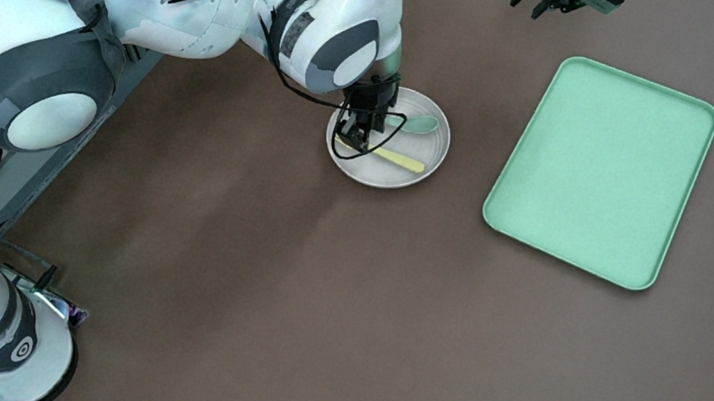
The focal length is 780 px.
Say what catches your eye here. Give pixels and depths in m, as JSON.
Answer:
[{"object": "green tray", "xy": [605, 171], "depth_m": 1.239}, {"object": "light green spoon", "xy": [410, 126], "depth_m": 1.292}, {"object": "yellow fork", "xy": [388, 155], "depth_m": 1.254}]

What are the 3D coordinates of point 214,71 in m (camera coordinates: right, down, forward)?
(-0.252, -0.228, 1.382)

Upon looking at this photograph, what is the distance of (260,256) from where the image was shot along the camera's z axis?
119.1cm

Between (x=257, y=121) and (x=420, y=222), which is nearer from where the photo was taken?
(x=420, y=222)

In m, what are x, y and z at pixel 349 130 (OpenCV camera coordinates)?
(-0.010, -0.099, 1.095)

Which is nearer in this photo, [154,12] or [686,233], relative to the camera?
[154,12]

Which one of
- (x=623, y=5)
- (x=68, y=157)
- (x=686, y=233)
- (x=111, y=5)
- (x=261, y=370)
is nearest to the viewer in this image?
(x=111, y=5)

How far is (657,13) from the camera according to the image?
1.412 m

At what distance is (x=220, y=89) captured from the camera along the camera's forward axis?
1.361 m

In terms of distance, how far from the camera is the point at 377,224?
121.1 cm

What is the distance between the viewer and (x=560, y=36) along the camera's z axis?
1393 millimetres

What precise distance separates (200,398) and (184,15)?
0.611m

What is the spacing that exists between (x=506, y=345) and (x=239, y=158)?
0.520 m

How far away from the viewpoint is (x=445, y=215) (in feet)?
3.987

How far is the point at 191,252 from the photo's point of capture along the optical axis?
3.931ft

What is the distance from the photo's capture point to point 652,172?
4.053 feet

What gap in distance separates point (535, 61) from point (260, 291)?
0.625 metres

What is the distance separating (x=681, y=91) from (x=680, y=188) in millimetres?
198
